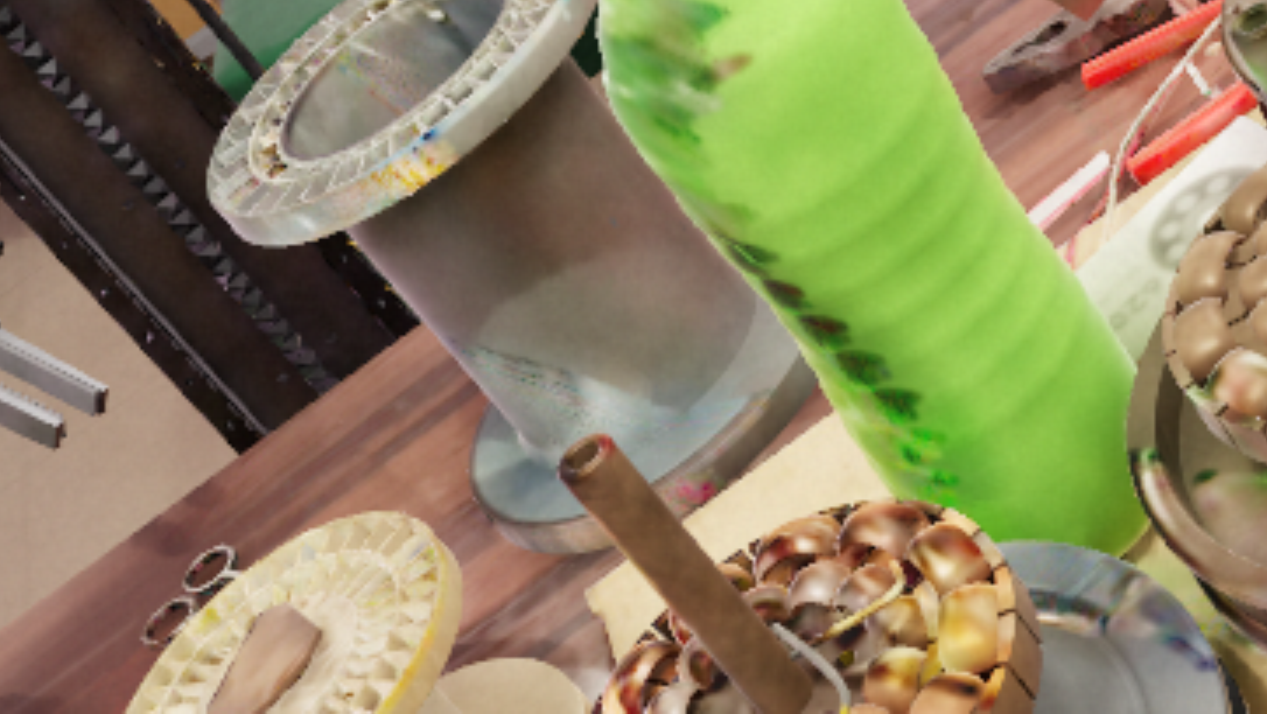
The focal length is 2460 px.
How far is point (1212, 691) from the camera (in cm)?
59.8
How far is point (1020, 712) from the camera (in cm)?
56.7
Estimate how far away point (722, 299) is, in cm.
89.1
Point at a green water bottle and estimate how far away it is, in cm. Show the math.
Location: (768, 40)
Edge pixels: (753, 290), (976, 131)
Span in pixels = sqrt((976 - 753)**2 + (290 - 131)**2) = 274 px
Actual span ~ 7.5 cm
Distance = focal length * actual span / span in pixels = 2460 * 7.5 / 274 = 67.3 cm
